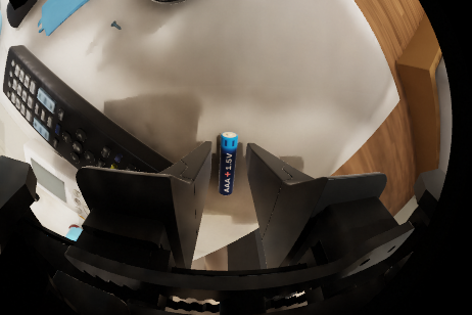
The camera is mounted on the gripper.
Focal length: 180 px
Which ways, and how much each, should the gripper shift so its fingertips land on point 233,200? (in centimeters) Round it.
Right by 1 centimetre; down by 5 centimetres; forward by 1 centimetre.
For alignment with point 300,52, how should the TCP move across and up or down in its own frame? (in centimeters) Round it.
Right by 4 centimetres; up by 6 centimetres.
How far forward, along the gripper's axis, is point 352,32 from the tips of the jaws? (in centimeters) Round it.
About 1 centimetre.
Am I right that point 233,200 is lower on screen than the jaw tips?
Yes.
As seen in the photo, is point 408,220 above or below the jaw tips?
In the photo, point 408,220 is below the jaw tips.
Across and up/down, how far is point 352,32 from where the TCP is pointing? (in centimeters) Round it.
Right by 9 centimetres; up by 9 centimetres.
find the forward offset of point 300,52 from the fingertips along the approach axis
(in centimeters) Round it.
About 1 centimetre.
